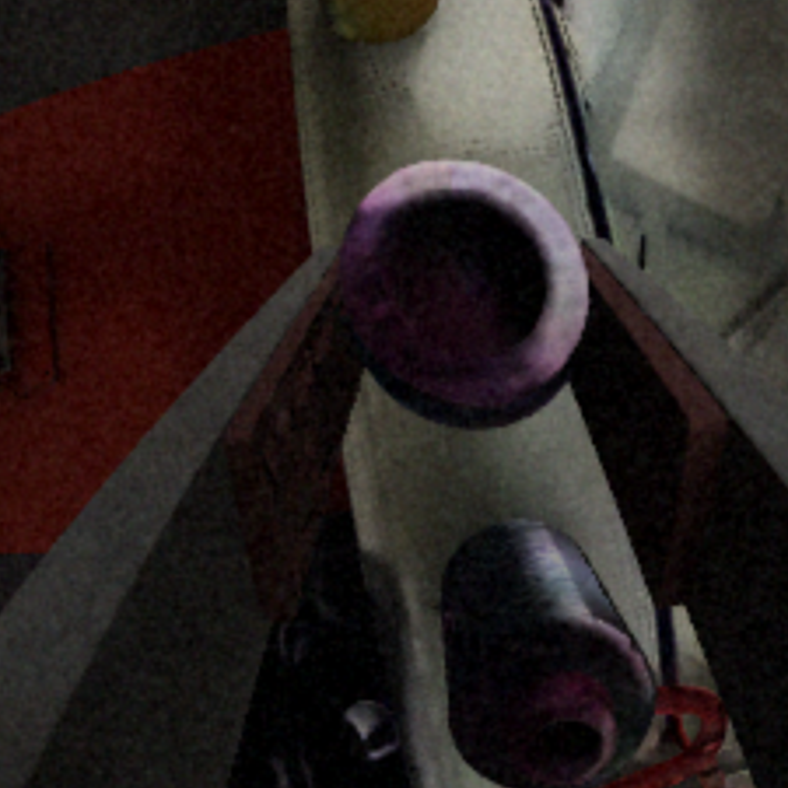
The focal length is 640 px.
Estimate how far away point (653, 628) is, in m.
0.204
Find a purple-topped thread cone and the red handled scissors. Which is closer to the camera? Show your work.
Purple-topped thread cone: at (450, 323), depth ≈ 6.9 cm
Red handled scissors: at (660, 775), depth ≈ 18.6 cm
Comparison: 6.9 < 18.6
Answer: purple-topped thread cone
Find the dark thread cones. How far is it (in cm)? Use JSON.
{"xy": [586, 698], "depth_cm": 10.4}
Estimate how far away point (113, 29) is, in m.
0.981
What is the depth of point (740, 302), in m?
0.218
